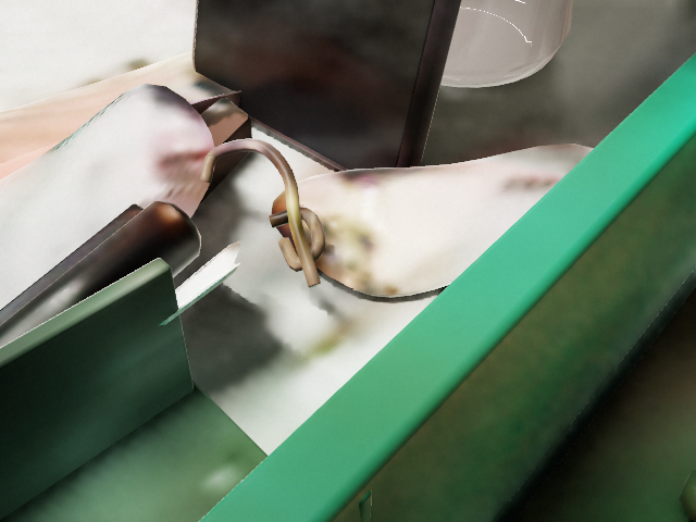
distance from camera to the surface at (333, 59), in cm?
Maybe 20.9 centimeters.
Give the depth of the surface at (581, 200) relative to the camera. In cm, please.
About 13.0 centimeters.
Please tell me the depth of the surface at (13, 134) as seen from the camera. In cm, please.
Maybe 21.9 centimeters.
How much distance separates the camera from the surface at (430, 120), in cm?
Roughly 20.5 centimeters from the viewpoint.
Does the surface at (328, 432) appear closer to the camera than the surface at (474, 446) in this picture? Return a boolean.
true
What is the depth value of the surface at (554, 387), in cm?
14.4 centimeters from the camera.
